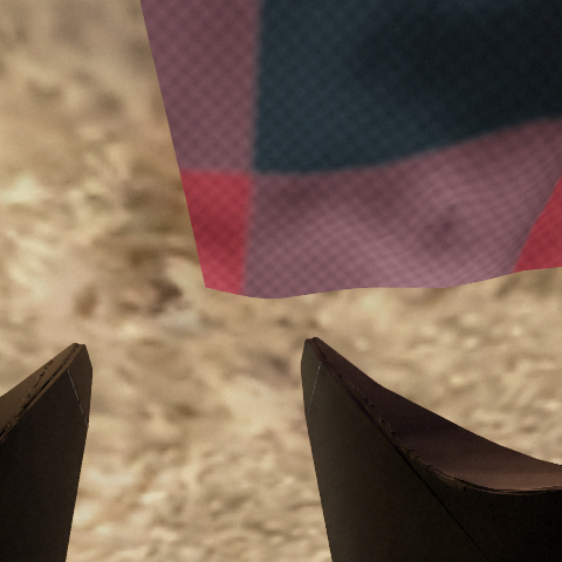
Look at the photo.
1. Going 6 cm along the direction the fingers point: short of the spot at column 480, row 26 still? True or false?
false
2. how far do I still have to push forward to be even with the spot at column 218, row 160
~3.2 cm
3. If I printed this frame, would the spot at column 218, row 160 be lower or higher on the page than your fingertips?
higher
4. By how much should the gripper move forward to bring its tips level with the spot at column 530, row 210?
~2.1 cm
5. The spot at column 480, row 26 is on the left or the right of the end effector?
right
